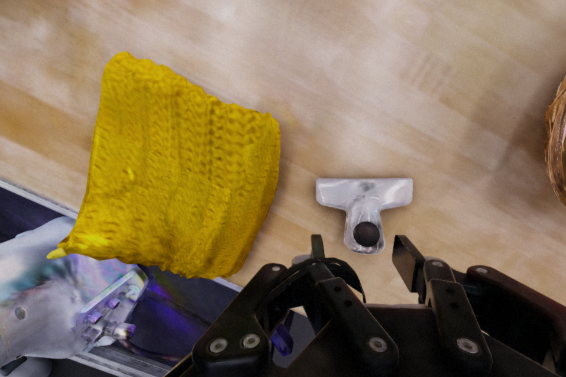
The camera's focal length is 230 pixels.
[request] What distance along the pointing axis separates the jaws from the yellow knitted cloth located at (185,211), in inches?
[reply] Estimated 0.9 inches.
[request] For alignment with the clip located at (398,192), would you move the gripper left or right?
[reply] The answer is right.
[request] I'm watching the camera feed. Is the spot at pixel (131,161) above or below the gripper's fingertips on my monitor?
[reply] The spot at pixel (131,161) appears above the gripper's fingertips in the camera image.
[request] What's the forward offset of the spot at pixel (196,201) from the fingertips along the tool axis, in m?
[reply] It's 0.024 metres.
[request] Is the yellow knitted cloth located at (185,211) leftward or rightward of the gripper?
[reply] It's left for the yellow knitted cloth located at (185,211).
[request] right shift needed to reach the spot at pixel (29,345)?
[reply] nope
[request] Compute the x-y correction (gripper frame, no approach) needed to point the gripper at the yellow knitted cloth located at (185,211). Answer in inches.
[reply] The in-plane displacement from the gripper axis to the yellow knitted cloth located at (185,211) amounts to 5.4 inches left and 0.7 inches up.
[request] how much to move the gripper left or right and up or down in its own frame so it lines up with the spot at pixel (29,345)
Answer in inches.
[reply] To center the spot at pixel (29,345) on the tool axis, the gripper moves 12.9 inches left and 5.2 inches down.
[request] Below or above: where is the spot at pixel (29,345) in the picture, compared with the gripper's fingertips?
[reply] In the picture, the spot at pixel (29,345) is below the gripper's fingertips.
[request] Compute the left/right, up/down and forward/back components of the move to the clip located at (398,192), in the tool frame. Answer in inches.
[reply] The hand-frame displacement from the fingertips to the clip located at (398,192) is 1.8 inches right, 1.1 inches up and 2.1 inches forward.
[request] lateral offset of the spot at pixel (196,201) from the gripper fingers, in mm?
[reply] It's 126 millimetres left.
